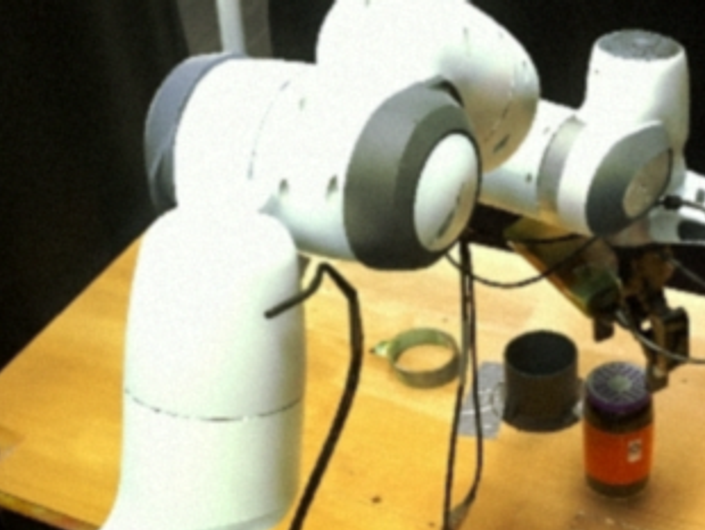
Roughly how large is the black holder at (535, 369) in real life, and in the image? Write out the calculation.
True size ~ 11.3 cm
Opposite edges: (540, 330), (540, 431)
Apparent size = 431 - 330 = 101 px
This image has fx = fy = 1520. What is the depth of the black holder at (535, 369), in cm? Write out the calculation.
Distance from the camera = focal length * true size / apparent size = 1520 * 11.3 / 101 = 170.1 cm
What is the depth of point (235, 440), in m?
0.878
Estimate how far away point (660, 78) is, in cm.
122.9
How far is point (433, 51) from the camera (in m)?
0.934
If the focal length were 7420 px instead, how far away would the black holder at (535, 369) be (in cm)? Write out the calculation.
Distance from the camera = focal length * true size / apparent size = 7420 * 11.3 / 101 = 830.2 cm
